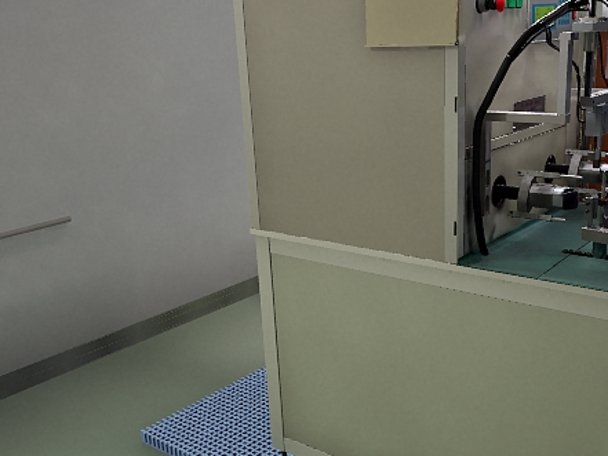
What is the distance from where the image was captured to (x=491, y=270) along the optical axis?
1449mm

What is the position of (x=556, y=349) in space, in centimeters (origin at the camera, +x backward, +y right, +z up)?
(-141.5, 48.2, -23.1)

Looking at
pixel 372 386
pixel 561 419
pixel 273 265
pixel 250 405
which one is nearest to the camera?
pixel 561 419

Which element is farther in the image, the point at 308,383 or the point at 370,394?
the point at 308,383

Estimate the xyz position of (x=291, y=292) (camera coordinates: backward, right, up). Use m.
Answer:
(-1.846, -0.030, -0.159)

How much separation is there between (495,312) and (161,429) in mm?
1222

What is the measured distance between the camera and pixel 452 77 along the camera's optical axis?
1416 mm

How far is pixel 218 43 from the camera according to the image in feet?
10.35

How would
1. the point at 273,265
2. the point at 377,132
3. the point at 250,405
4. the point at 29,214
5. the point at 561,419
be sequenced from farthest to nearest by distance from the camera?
the point at 29,214
the point at 250,405
the point at 273,265
the point at 377,132
the point at 561,419

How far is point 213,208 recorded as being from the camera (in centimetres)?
324.7

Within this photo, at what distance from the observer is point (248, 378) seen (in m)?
2.58

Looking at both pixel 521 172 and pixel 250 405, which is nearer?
pixel 521 172

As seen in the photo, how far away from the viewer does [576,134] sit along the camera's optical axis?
1.84 metres

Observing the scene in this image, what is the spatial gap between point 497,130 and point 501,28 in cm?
20.1

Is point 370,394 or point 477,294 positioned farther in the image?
point 370,394

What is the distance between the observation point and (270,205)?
1.81 m

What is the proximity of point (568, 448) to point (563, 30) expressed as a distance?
3.075ft

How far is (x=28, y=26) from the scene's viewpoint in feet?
8.35

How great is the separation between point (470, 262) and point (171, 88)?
1.83 metres

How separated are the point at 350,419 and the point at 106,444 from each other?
0.88 meters

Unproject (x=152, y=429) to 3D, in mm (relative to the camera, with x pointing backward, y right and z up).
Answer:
(-2286, -459, -611)

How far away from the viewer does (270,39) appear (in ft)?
5.53

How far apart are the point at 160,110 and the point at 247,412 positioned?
4.150 feet
